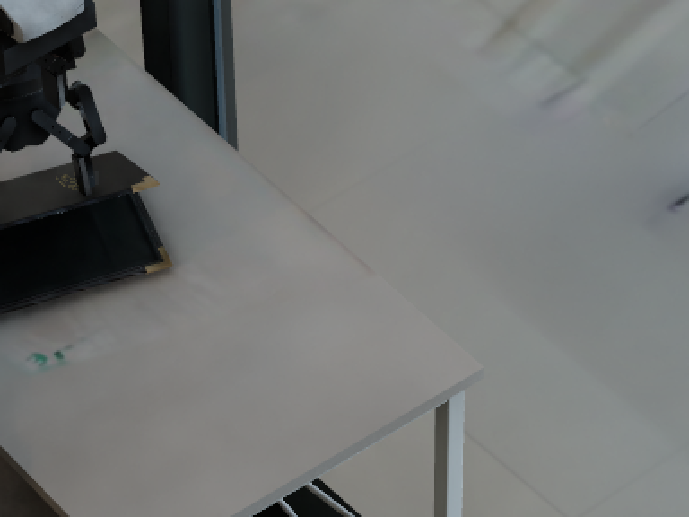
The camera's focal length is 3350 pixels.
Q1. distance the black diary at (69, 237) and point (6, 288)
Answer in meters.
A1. 0.09 m.

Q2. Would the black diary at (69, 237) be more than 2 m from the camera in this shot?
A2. Yes.

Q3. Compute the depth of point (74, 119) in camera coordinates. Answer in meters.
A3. 3.32 m.

